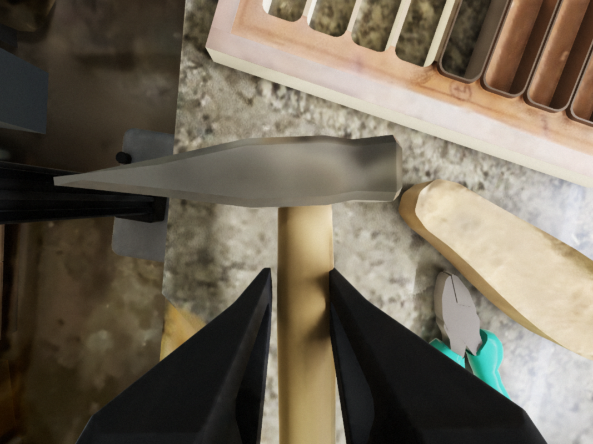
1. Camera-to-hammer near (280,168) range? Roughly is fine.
0.09 m
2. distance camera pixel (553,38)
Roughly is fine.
0.14 m
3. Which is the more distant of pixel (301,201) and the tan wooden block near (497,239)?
The tan wooden block near (497,239)
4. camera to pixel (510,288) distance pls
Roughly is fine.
0.14 m
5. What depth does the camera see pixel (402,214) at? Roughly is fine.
0.15 m
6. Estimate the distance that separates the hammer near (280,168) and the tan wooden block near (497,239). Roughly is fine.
0.12 m
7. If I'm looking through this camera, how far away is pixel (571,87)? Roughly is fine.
0.14 m
